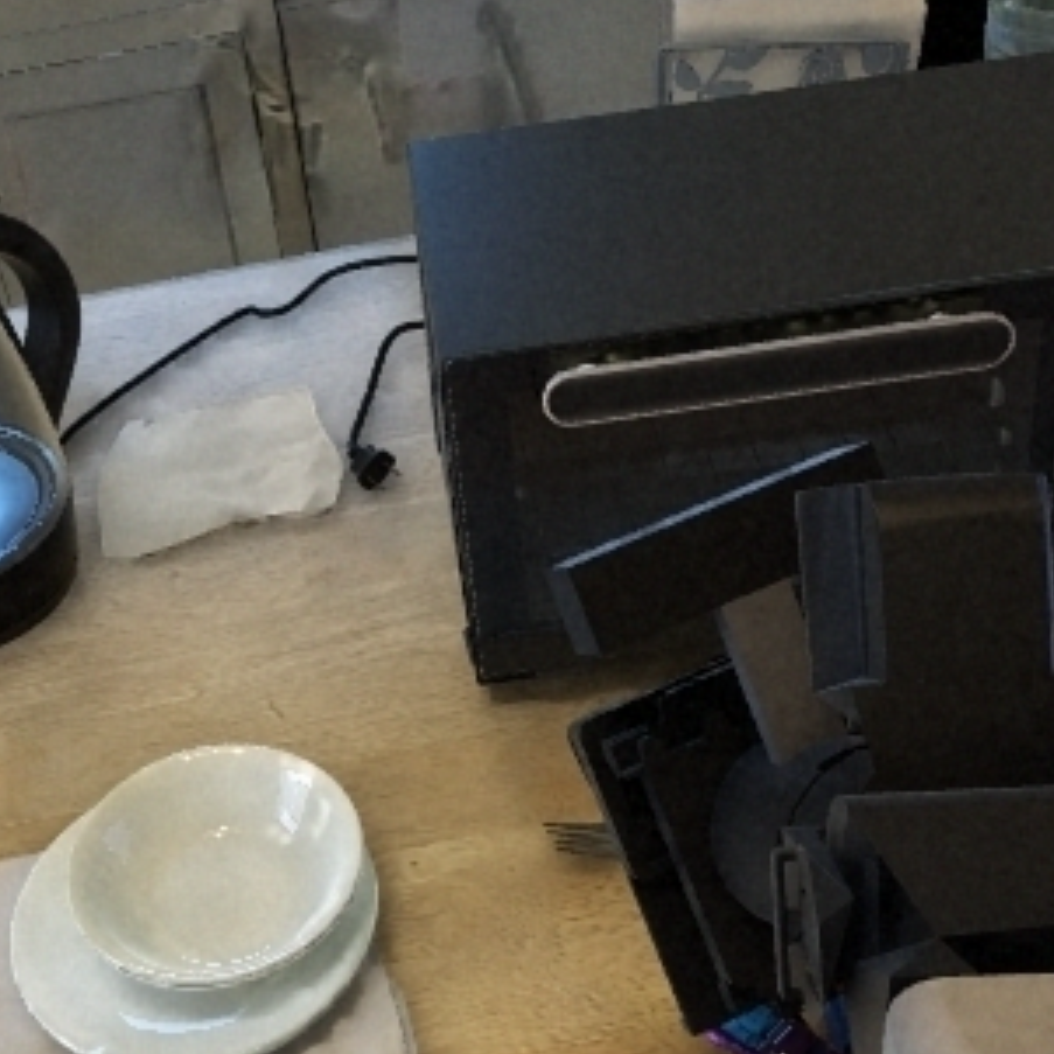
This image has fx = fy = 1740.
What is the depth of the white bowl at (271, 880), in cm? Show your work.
Physical size ≈ 13.6 cm
Edges: (66, 864), (359, 864)
Size in pixels = 359 − 66 = 293 px
Depth = focal length × physical size ÷ size in pixels = 1740 × 13.6 ÷ 293 = 80.8 cm
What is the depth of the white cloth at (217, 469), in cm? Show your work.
Physical size ≈ 14.6 cm
Edges: (98, 498), (332, 442)
Size in pixels = √((332 − 98)² + (498 − 442)²) = 241 px
Depth = focal length × physical size ÷ size in pixels = 1740 × 14.6 ÷ 241 = 105.4 cm
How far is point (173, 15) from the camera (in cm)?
200.2
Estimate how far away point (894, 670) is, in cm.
37.4
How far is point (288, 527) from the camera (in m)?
1.031
